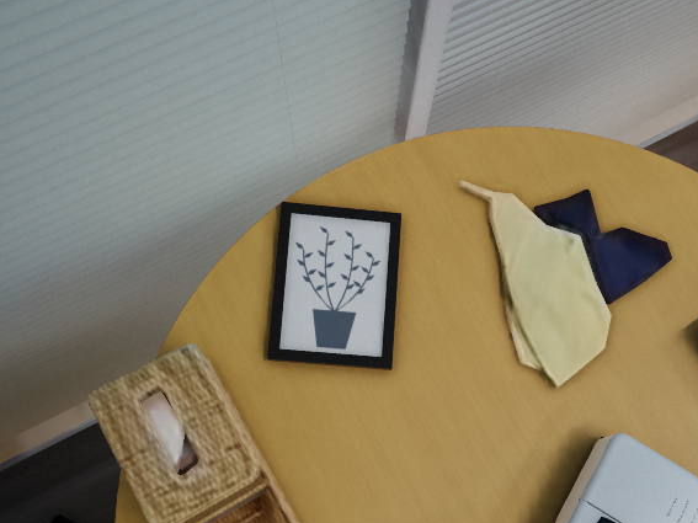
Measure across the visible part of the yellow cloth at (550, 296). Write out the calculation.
Actual size ~ 24.3 cm
Edge pixels: (516, 196), (577, 372)
Apparent size = sqrt((577 - 516)**2 + (372 - 196)**2) = 186 px
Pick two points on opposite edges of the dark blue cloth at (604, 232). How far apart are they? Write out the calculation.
Actual size ~ 14.7 cm
Edge pixels: (574, 194), (643, 281)
Apparent size = sqrt((643 - 574)**2 + (281 - 194)**2) = 111 px
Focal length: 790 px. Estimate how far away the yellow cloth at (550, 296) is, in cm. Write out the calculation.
Depth = focal length * actual size / apparent size = 790 * 24.3 / 186 = 103.2 cm
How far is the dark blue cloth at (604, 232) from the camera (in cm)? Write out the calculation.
Depth = focal length * actual size / apparent size = 790 * 14.7 / 111 = 104.6 cm
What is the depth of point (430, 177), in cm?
107.2
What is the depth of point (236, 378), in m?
0.979
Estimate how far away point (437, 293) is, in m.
1.025
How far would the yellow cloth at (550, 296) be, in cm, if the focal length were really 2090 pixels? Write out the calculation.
Depth = focal length * actual size / apparent size = 2090 * 24.3 / 186 = 273.0 cm
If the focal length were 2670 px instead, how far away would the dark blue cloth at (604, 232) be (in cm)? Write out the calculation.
Depth = focal length * actual size / apparent size = 2670 * 14.7 / 111 = 353.6 cm
